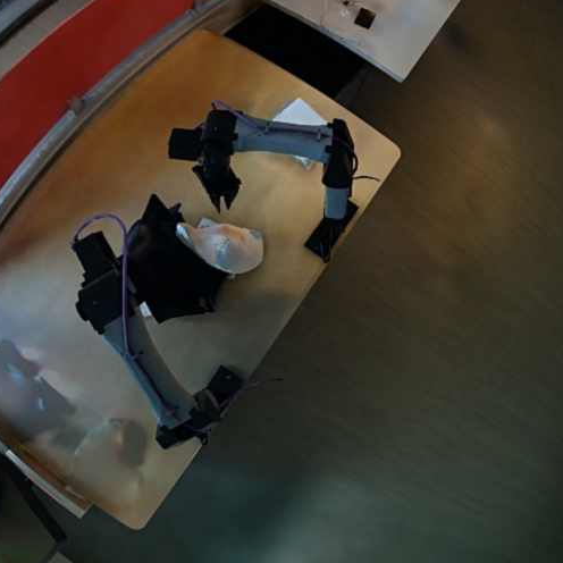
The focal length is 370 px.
Q: The point at column 43, row 165 to the crumpled white towel near column 232, row 240, how far? A rough figure will do.
A: 70 cm
Q: The point at column 262, row 497 to the point at column 219, row 439, how far? A rough figure will do.
A: 37 cm
Q: The point at column 182, row 422 to the point at column 484, row 337, how far? A rough figure will do.
A: 194 cm
Q: The point at column 465, row 217 to the point at column 210, row 95, how far? A rough figure will do.
A: 166 cm
Q: Tell me if the crumpled white towel near column 232, row 240 is beyond 230 cm from the camera. Yes or no?
A: no
Q: Judge whether the point at column 43, row 165 lies more than 230 cm away from the camera. Yes or no?
A: no
Q: Tell me: the point at column 484, row 337 or the point at column 262, row 497, which is nearer the camera?
A: the point at column 262, row 497
